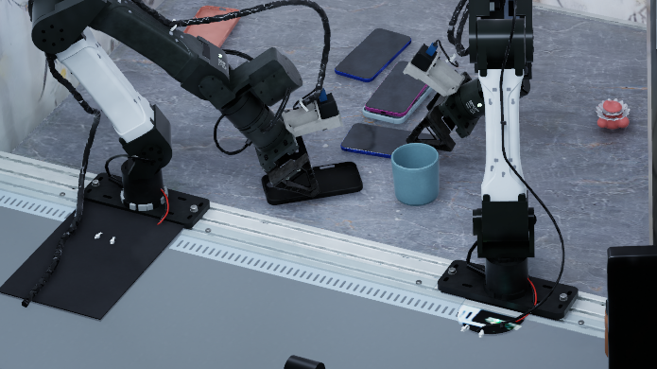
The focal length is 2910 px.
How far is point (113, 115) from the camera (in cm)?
437.7
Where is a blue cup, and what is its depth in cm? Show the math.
Position in the image: (421, 162)
Edge pixels: (414, 143), (414, 206)
Apparent span = 206 - 143 = 63 px
Actual span ≈ 9.8 cm
Distance = focal length × actual span / apparent span = 2910 × 9.8 / 63 = 452.7 cm
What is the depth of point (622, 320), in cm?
350.6
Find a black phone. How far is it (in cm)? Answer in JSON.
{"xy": [360, 69], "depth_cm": 476.6}
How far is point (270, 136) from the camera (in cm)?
441.3
